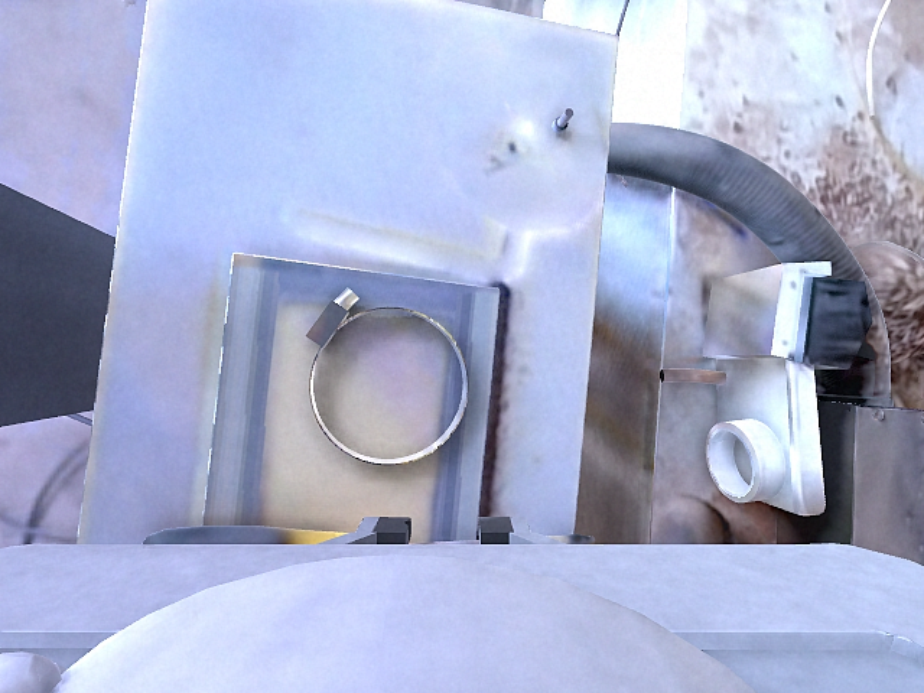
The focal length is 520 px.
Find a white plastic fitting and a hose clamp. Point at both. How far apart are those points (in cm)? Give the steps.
White plastic fitting: pixel (817, 315), depth ≈ 43.1 cm
Hose clamp: pixel (328, 316), depth ≈ 25.4 cm
Gap across the image ≈ 36.2 cm
Depth gap = 43.1 − 25.4 = 17.7 cm
Straight-line distance = √(gap across the image² + depth gap²) = √(36.2² + 17.7²) = 40.3 cm
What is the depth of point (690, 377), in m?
0.488
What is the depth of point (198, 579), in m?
0.096
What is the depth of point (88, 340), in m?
0.395
